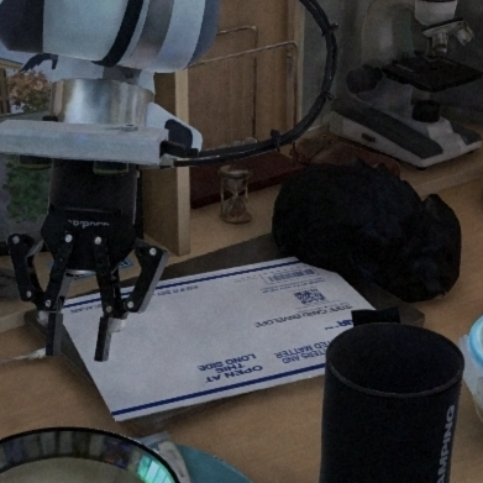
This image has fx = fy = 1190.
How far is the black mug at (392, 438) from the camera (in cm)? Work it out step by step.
True span ≈ 10.0 cm
Opposite edges: (321, 429), (453, 446)
Span in pixels = √((453 - 321)² + (446 - 429)²) = 133 px
Depth = focal length × true span / span in pixels = 1190 × 10.0 / 133 = 89.5 cm
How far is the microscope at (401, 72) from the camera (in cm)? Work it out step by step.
True span ≈ 17.4 cm
Opposite edges: (347, 72), (482, 72)
Span in pixels = 482 - 347 = 135 px
Depth = focal length × true span / span in pixels = 1190 × 17.4 / 135 = 153.4 cm
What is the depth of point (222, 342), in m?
1.226
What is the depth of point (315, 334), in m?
1.230
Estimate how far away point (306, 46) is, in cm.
161.0
